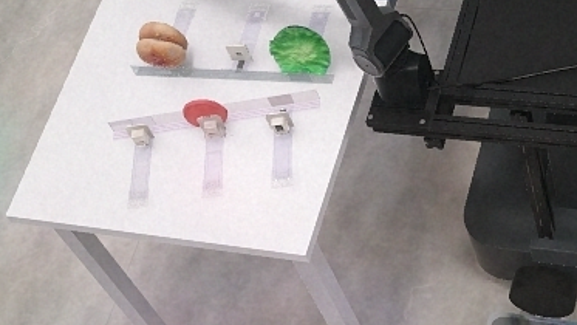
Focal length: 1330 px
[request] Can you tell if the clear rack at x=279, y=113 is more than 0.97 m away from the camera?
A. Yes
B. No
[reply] A.
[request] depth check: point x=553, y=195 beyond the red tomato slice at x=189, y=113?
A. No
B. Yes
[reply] B.
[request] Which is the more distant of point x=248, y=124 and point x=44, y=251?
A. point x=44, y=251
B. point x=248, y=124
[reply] A.
